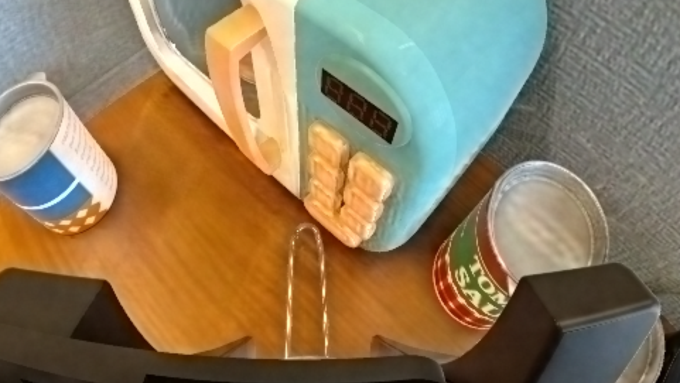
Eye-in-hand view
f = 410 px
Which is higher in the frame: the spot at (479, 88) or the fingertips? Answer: The spot at (479, 88).
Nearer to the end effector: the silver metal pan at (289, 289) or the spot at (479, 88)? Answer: The silver metal pan.
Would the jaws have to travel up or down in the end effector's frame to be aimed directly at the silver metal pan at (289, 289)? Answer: Down.
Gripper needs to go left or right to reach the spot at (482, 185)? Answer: Right.
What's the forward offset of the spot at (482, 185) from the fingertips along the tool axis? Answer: 4.8 inches.
